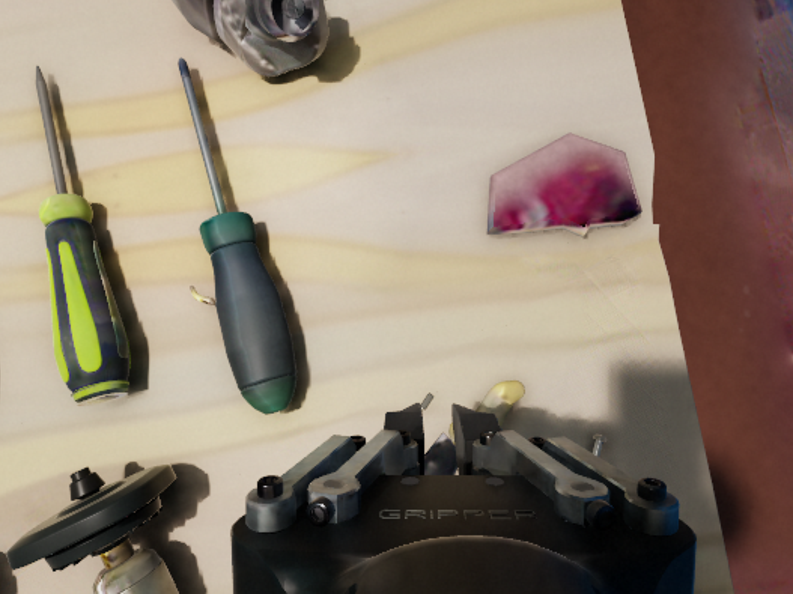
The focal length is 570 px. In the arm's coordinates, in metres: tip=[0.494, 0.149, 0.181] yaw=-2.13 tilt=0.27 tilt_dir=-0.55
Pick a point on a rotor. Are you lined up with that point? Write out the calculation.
Rotor: pixel (86, 525)
Spot straight below the gripper: (429, 403)
Gap right in the picture: about -0.156 m
Gap up in the picture: about -0.052 m
Picture right, in the arm's axes = (cos(yaw), sin(yaw)) = (cos(-2.13), sin(-2.13)) = (-0.531, -0.848)
Picture up, in the arm's axes = (-sin(yaw), cos(yaw)) = (0.848, -0.531)
Move = gap right * picture right + gap up * picture up = -0.156 * (-0.531, -0.848) + (-0.052) * (0.848, -0.531) = (0.039, 0.160) m
New position = tip + move = (0.494, 0.149) + (0.039, 0.160) = (0.533, 0.309) m
Distance to move = sqrt(0.039^2 + 0.160^2) = 0.165 m
Lined up (within 0.02 m)? 0.165 >= 0.02, so no
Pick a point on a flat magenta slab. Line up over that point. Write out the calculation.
Flat magenta slab: pixel (592, 179)
Spot straight below the gripper: (429, 403)
Gap right in the picture: about 0.096 m
Gap up in the picture: about 0.128 m
Picture right, in the arm's axes = (cos(yaw), sin(yaw)) = (cos(-2.13), sin(-2.13)) = (-0.531, -0.848)
Picture up, in the arm's axes = (-sin(yaw), cos(yaw)) = (0.848, -0.531)
Move = gap right * picture right + gap up * picture up = 0.096 * (-0.531, -0.848) + 0.128 * (0.848, -0.531) = (0.058, -0.149) m
New position = tip + move = (0.494, 0.149) + (0.058, -0.149) = (0.552, 0.000) m
Distance to move = sqrt(0.058^2 + (-0.149)^2) = 0.160 m
Lined up before the move (within 0.02 m)? 0.160 >= 0.02, so no
